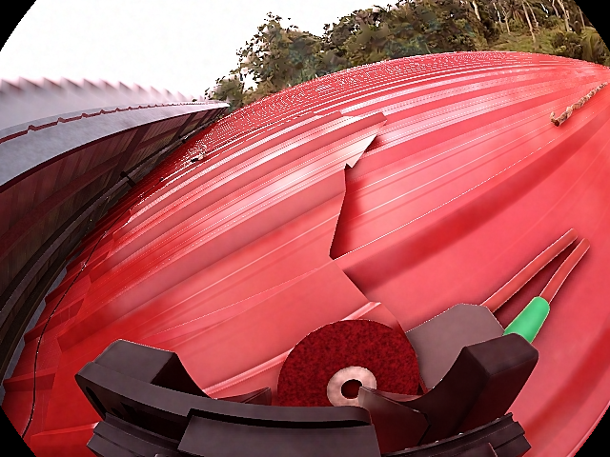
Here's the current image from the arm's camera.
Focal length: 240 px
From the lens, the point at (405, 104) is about 34.5 inches away.
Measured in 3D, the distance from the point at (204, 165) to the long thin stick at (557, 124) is 51.8 inches.
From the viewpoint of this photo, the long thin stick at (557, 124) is 13.9 inches away.
